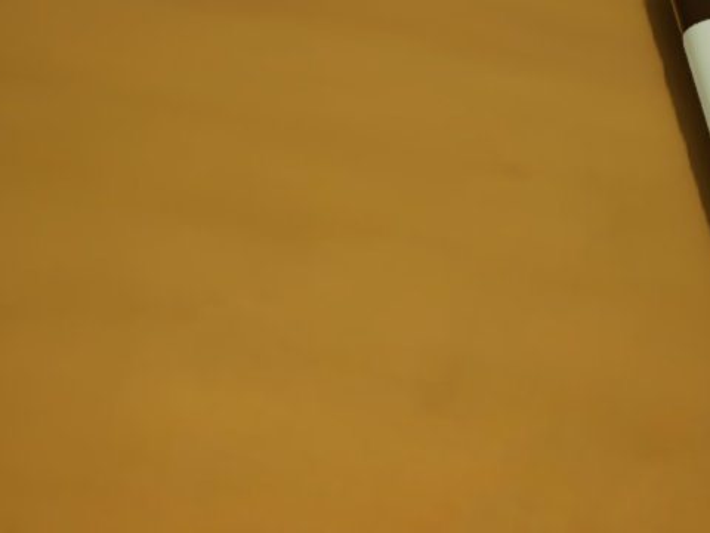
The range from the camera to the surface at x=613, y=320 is forty-one centimetres.
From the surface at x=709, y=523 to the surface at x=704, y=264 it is four centimetres.
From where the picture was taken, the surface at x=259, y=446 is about forty-one centimetres away.
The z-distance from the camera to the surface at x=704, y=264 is forty-one centimetres.
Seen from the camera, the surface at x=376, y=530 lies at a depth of forty-one centimetres.
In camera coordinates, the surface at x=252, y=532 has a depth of forty-one centimetres.
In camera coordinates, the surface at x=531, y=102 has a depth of forty-two centimetres.
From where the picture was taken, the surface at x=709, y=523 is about forty centimetres away.
